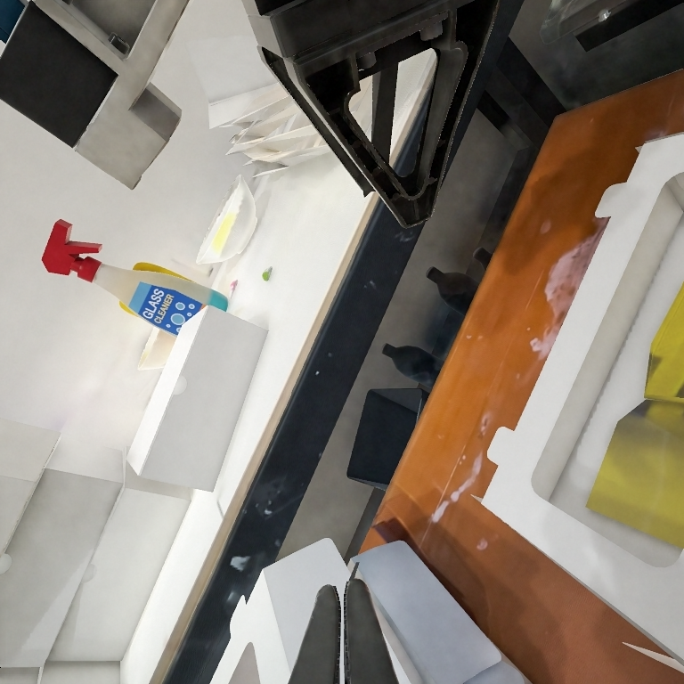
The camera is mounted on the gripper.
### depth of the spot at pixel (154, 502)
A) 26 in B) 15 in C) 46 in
B

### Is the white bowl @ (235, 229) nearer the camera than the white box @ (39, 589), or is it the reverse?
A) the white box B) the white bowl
A

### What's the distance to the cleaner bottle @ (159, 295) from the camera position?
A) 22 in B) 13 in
A

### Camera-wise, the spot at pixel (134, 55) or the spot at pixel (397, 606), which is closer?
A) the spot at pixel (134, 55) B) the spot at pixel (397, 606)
A

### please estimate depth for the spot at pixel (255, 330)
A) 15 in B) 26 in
A

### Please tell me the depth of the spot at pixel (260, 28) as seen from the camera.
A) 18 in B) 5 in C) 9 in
B

